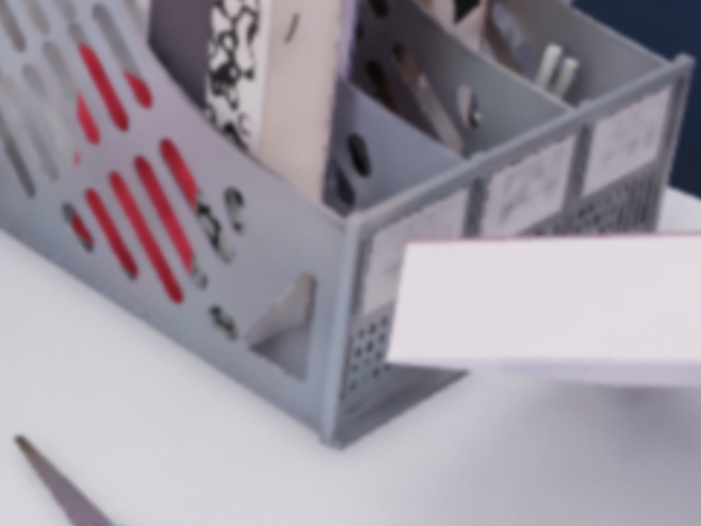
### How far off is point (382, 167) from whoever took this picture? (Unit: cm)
80.3

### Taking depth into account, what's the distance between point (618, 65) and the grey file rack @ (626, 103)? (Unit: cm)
6.2

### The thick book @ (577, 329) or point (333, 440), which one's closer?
thick book @ (577, 329)

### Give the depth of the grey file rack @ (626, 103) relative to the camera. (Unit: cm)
83.4

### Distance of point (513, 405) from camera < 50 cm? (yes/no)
no

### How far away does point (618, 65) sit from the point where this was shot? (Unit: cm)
89.2

